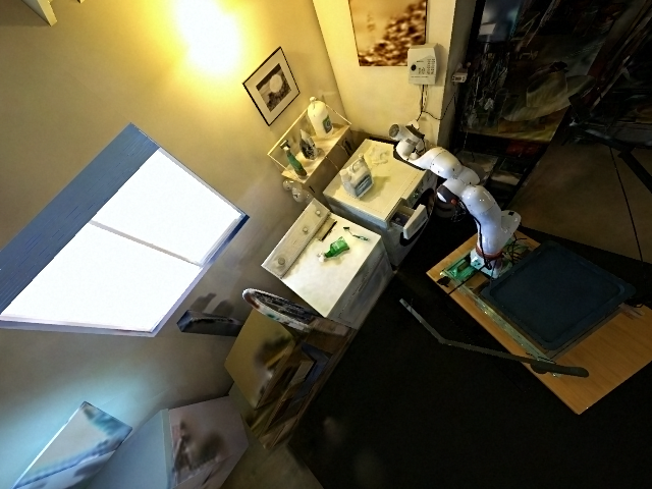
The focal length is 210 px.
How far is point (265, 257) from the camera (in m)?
2.009
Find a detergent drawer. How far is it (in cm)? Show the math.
Location: (415, 220)
Edges: (399, 230), (420, 203)
Size in the image = √((420 - 399)² + (230 - 203)²) = 34 px
Real size ≈ 23.8 cm
Depth = focal length × real size / size in the image = 210 × 23.8 / 34 = 147.0 cm
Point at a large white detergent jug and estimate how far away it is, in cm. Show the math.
Location: (361, 176)
Edges: (345, 190), (368, 168)
Size in the image = √((368 - 345)² + (190 - 168)²) = 32 px
Real size ≈ 24.9 cm
Depth = focal length × real size / size in the image = 210 × 24.9 / 32 = 163.4 cm
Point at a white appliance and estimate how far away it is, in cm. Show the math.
Location: (352, 310)
Edges: (345, 319), (386, 258)
Size in the image = √((386 - 345)² + (319 - 258)²) = 73 px
Real size ≈ 64.1 cm
Depth = focal length × real size / size in the image = 210 × 64.1 / 73 = 184.4 cm
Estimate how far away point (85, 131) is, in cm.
91.1
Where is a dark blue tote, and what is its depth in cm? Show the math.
Location: (551, 313)
Edges: (515, 325), (594, 263)
Size in the image = √((594 - 515)² + (325 - 263)²) = 100 px
Real size ≈ 47.8 cm
Depth = focal length × real size / size in the image = 210 × 47.8 / 100 = 100.4 cm
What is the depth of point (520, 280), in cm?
114.3
